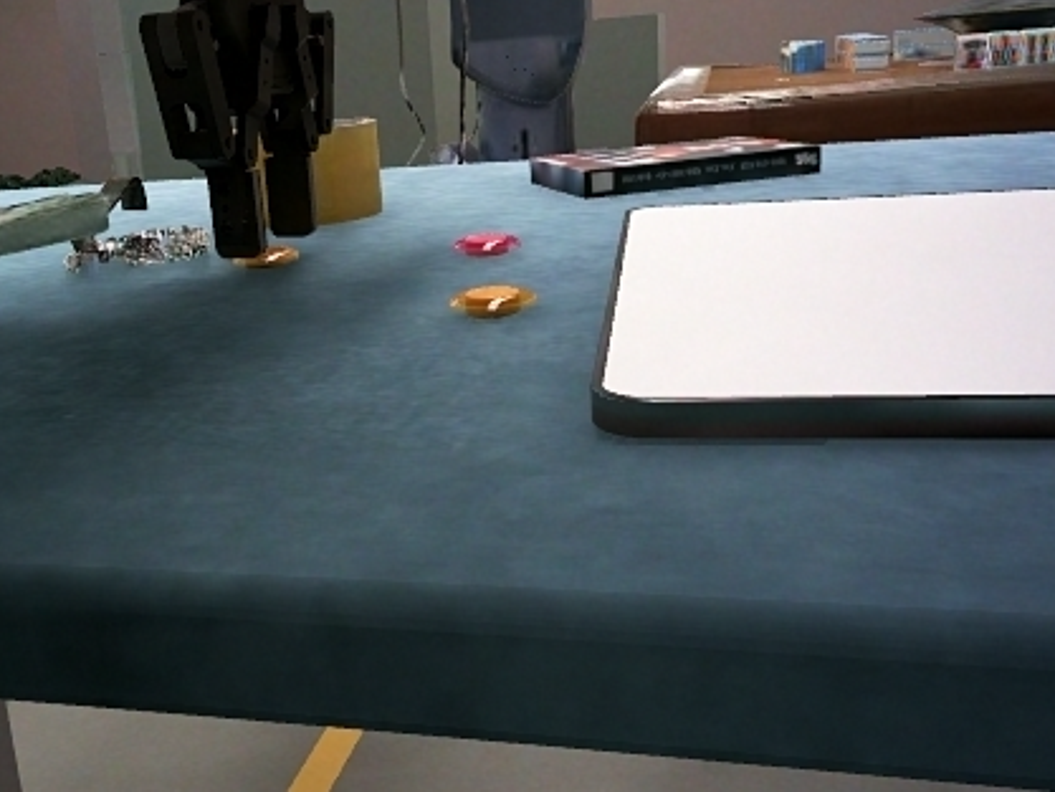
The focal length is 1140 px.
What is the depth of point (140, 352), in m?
0.38
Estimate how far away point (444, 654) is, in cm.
19.3
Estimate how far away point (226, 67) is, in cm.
47.3
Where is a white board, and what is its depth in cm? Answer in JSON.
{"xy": [924, 350], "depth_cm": 27.5}
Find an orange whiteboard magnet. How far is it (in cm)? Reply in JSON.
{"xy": [502, 294], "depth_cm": 38.5}
